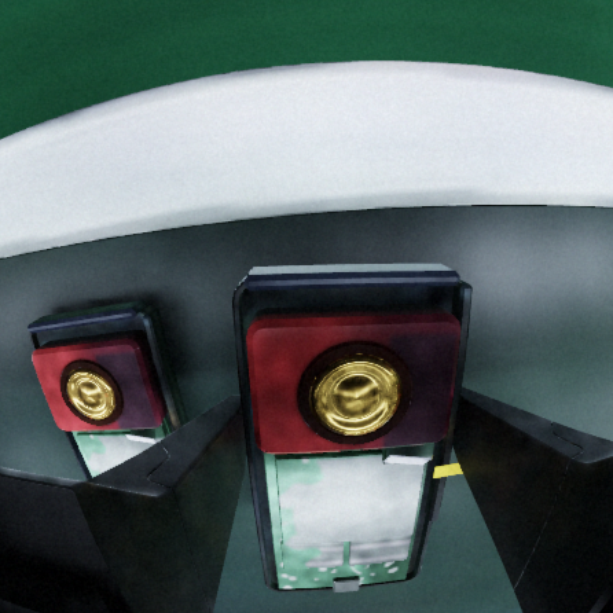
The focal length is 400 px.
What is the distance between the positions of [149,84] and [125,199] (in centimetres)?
4.1

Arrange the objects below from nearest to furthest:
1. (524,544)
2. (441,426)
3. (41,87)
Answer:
(524,544), (441,426), (41,87)

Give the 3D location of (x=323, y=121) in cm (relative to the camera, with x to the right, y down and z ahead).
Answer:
(0.5, -5.8, 11.7)

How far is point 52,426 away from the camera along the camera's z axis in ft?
0.493

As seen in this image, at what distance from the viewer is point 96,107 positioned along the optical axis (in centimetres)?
11.4

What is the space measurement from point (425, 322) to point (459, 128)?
0.074 meters

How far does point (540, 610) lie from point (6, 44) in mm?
244

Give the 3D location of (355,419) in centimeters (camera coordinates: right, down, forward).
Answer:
(1.1, 2.6, 8.9)

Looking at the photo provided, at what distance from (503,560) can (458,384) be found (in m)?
0.045

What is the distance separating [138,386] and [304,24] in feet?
0.437

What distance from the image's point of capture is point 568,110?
11.3 cm

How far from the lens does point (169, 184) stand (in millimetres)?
123

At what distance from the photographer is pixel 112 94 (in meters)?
0.117

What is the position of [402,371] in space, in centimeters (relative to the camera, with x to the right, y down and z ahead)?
(2.1, 1.4, 8.6)

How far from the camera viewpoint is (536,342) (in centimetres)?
13.9

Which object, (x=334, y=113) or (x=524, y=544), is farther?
(x=334, y=113)

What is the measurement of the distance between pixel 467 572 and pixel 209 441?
194mm

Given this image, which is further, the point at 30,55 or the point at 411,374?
the point at 30,55

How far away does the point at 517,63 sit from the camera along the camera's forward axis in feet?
0.372

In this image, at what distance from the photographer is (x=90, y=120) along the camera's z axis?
0.115 metres

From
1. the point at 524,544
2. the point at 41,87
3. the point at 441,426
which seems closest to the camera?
the point at 524,544

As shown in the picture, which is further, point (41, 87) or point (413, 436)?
point (41, 87)

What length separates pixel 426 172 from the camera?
12.1 centimetres
